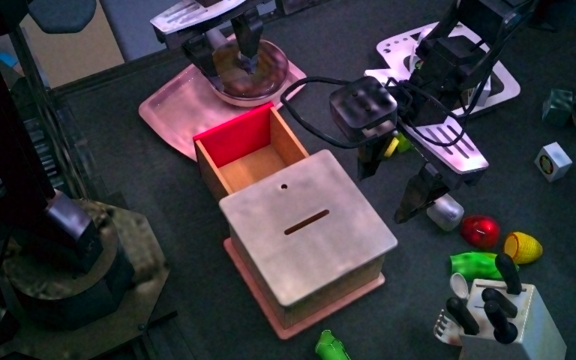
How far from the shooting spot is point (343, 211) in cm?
76.0

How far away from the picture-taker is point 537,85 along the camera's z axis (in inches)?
39.60

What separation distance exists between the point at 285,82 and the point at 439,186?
390 millimetres

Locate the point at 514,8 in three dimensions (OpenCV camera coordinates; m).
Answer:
(0.185, -0.140, 0.547)

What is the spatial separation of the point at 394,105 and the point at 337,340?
0.327m

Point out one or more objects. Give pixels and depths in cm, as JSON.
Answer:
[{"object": "green block", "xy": [554, 100], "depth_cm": 94.3}, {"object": "green elongated toy", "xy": [326, 345], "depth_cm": 75.0}, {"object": "box", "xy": [253, 170], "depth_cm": 90.0}]

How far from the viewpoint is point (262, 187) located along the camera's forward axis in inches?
30.58

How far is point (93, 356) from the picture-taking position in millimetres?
739

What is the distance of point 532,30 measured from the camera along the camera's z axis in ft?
3.504

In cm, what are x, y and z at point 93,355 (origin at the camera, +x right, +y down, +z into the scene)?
(-21.5, 19.4, 74.0)

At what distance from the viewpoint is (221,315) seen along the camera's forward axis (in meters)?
0.807

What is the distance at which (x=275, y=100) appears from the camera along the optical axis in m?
0.982

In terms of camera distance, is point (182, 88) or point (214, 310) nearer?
point (214, 310)

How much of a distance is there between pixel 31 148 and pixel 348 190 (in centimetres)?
35.4

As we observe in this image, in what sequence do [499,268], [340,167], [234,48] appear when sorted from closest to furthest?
[499,268] → [340,167] → [234,48]

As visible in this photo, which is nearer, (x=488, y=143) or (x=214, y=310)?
(x=214, y=310)

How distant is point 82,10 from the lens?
1321 millimetres

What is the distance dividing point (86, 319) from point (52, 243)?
0.383 feet
